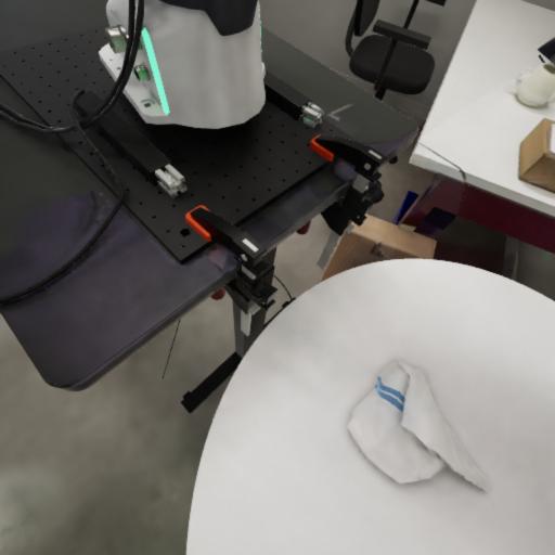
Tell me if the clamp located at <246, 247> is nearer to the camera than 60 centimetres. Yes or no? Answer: Yes
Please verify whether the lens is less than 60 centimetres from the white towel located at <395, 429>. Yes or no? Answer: Yes
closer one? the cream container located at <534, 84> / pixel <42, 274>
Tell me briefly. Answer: Going with pixel <42, 274>.
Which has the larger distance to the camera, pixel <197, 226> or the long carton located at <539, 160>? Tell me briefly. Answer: The long carton located at <539, 160> is further away.
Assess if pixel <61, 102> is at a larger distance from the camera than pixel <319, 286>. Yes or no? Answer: No
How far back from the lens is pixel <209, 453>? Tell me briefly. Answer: Estimated at 43.5 centimetres.
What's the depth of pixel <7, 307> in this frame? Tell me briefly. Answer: Around 27.0 centimetres.
